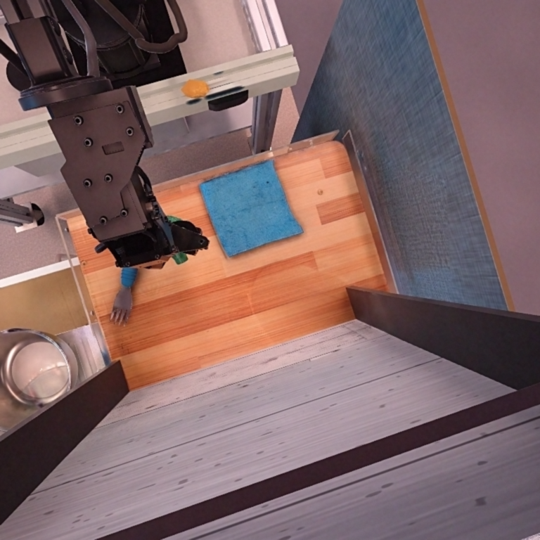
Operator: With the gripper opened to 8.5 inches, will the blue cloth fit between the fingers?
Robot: Yes.
